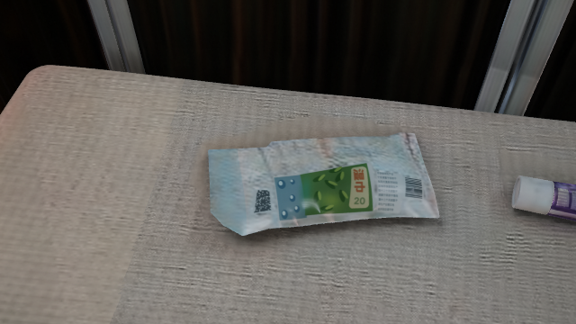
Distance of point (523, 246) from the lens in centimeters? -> 54.6
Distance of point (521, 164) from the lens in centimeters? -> 60.2
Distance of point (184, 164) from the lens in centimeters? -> 60.9
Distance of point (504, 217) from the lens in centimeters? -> 56.6
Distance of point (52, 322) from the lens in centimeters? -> 50.7
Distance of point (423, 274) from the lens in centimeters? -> 53.1
